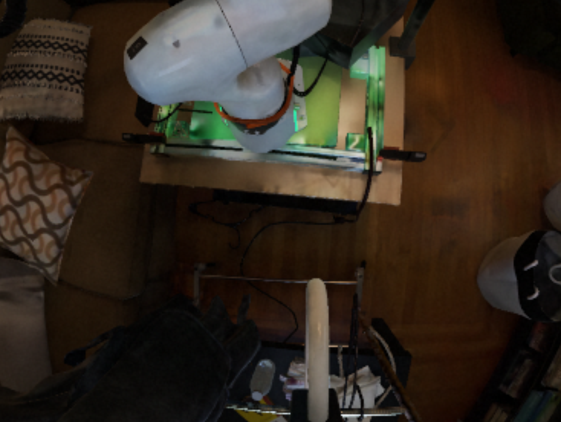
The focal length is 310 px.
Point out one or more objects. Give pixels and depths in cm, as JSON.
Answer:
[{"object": "bottle", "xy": [263, 367], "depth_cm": 85.0}, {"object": "patterned pillow", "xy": [37, 227], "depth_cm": 84.4}, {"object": "laundry basket", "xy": [517, 269], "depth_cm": 95.1}, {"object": "fringed pillow", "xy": [40, 60], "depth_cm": 84.7}]

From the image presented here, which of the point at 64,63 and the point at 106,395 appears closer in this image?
the point at 106,395

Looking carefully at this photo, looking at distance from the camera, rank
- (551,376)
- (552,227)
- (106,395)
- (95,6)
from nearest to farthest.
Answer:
(106,395)
(551,376)
(95,6)
(552,227)

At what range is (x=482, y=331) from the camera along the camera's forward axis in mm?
1271

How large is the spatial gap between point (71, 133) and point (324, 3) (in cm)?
119.2

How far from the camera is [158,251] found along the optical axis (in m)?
1.29

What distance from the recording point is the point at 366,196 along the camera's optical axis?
0.64m

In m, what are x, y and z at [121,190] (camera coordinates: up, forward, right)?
(0.071, 1.008, -0.569)

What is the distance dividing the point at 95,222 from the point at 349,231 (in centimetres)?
105.9

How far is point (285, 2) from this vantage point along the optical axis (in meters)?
0.26

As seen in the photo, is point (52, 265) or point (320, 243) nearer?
point (52, 265)

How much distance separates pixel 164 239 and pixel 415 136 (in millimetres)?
1263

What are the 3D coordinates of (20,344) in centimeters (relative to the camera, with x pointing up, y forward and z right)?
(-54.5, 88.5, -109.1)

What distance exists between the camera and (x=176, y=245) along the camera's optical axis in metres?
1.44

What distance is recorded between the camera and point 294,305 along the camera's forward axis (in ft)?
4.51

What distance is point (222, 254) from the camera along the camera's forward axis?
1.42 meters

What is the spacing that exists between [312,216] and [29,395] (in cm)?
125.1

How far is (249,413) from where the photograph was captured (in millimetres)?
906
